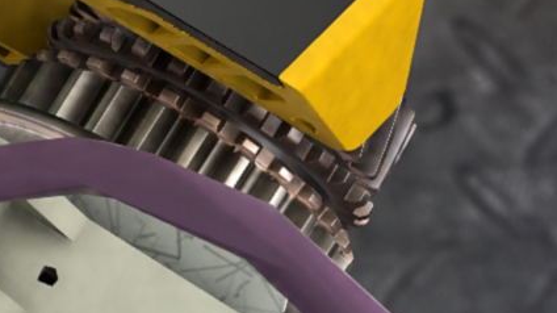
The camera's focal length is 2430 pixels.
The z-distance from the camera to the spot at pixel column 435, row 8 is 0.622 metres.
From where the picture was taken, the spot at pixel column 174, row 299 is about 0.343 metres away.
The distance between the lens and the spot at pixel column 21, row 80 is 0.428 metres.
Depth-wise, the spot at pixel column 518, row 46 exceeds the spot at pixel column 95, row 67 by 0.199 metres.
In this image, the depth of the spot at pixel column 88, row 274 is roughly 0.343 metres.
